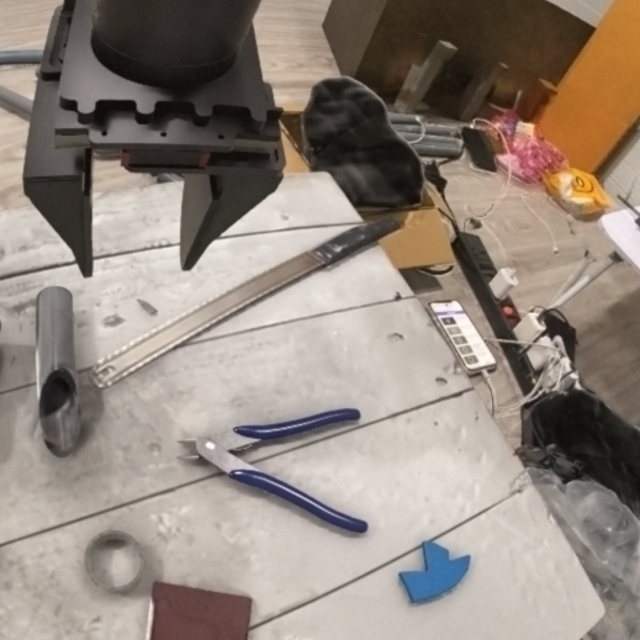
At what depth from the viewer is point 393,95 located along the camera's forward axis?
1399 mm

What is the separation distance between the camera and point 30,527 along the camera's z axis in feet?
0.797

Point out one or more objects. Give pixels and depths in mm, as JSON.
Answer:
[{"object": "black bag", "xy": [352, 155], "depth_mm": 871}]

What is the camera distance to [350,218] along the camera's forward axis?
1.595 ft

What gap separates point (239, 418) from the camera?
32.5 cm

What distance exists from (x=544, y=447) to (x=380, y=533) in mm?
500

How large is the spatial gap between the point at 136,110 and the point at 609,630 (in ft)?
2.109

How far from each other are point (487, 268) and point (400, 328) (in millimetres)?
637

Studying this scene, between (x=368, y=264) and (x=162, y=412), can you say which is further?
(x=368, y=264)

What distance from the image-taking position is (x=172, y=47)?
5.84 inches

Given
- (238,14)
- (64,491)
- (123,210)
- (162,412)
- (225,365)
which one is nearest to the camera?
(238,14)

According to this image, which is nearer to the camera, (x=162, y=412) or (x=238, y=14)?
(x=238, y=14)

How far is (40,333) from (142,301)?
0.267 ft

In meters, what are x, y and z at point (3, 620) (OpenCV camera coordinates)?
(-0.174, 0.149, 0.206)

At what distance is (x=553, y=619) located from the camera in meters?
0.290

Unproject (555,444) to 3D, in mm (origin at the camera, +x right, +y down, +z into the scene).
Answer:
(355, 181, 707)

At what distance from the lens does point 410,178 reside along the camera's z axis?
86.1cm

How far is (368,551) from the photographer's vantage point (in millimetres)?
292
